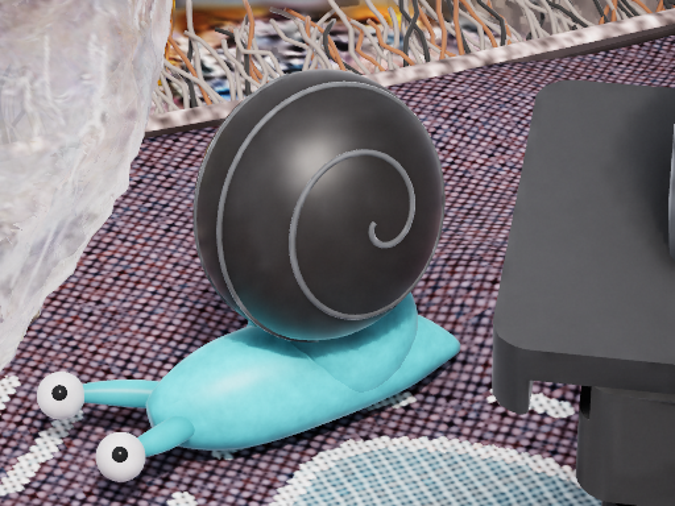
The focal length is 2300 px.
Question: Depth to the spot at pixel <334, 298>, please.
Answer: Roughly 0.530 m.

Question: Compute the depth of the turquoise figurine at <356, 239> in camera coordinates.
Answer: Roughly 0.523 m from the viewpoint.

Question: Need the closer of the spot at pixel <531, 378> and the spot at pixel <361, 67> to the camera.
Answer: The spot at pixel <531, 378> is closer to the camera.

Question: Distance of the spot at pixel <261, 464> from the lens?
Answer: About 0.561 m from the camera.

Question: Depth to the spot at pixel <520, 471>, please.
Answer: It's roughly 0.557 m from the lens.

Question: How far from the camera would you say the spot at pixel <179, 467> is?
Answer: I'd estimate 0.560 m.

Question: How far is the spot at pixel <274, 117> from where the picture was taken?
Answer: The camera is 0.526 m from the spot at pixel <274, 117>.

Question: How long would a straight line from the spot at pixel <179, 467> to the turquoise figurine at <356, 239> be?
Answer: 0.079 m

